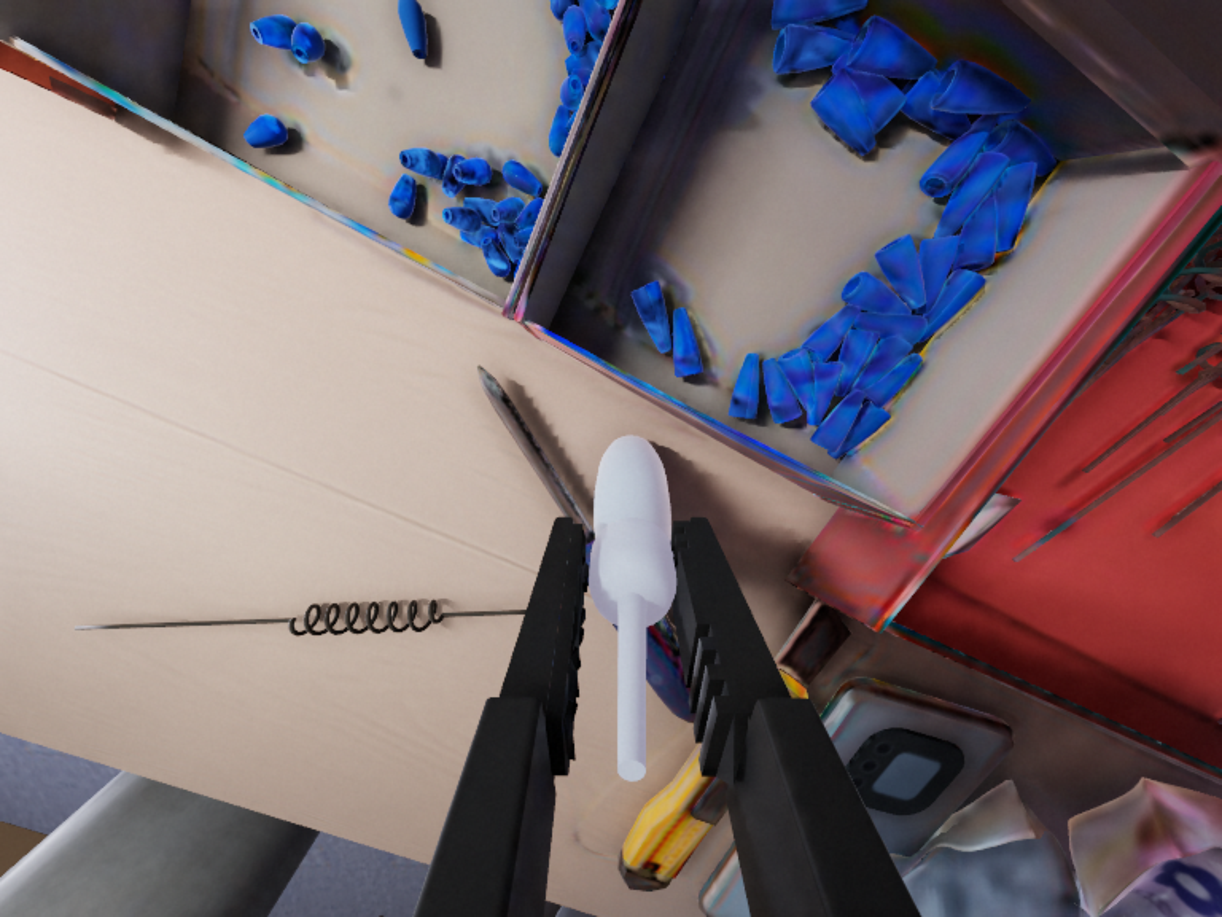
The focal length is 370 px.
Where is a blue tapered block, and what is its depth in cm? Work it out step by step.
Position in the image: (745, 379)
Opposite edges: (742, 416), (751, 353)
Apparent size = sqrt((751 - 742)^2 + (416 - 353)^2) = 64 px
Real size: about 2.0 cm
Distance from the camera = focal length * real size / apparent size = 370 * 2.0 / 64 = 11.6 cm
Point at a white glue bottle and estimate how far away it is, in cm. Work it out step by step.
Position in the image: (642, 476)
Opposite edges: (595, 487), (667, 487)
Apparent size = 667 - 595 = 72 px
Real size: about 1.9 cm
Distance from the camera = focal length * real size / apparent size = 370 * 1.9 / 72 = 9.8 cm
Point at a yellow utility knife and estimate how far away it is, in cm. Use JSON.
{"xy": [686, 822], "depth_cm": 16.9}
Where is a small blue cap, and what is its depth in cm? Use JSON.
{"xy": [414, 35], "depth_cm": 9.2}
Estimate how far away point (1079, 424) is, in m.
0.123
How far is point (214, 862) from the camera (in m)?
0.258
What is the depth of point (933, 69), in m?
0.090
